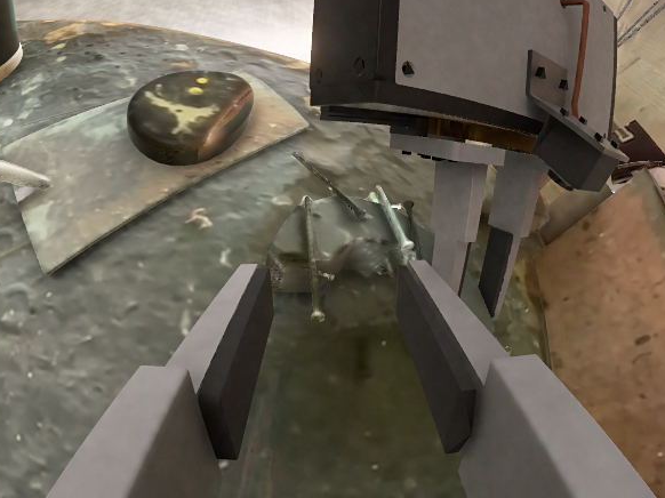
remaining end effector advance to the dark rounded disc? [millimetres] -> Roughly 118mm.
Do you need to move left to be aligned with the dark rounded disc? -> yes
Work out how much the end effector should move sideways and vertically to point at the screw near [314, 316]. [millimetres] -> Shift 6mm to the left and 23mm down.
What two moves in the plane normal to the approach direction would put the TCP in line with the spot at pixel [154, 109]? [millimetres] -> 94mm to the left and 57mm up to line up with the spot at pixel [154, 109].
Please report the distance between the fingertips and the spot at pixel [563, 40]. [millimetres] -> 136mm in a straight line.
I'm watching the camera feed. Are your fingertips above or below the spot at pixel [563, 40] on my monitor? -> In the shot, the fingertips are below the spot at pixel [563, 40].
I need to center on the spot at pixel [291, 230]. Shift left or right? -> Left!
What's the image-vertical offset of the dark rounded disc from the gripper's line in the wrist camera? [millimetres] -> The dark rounded disc is 59mm up.
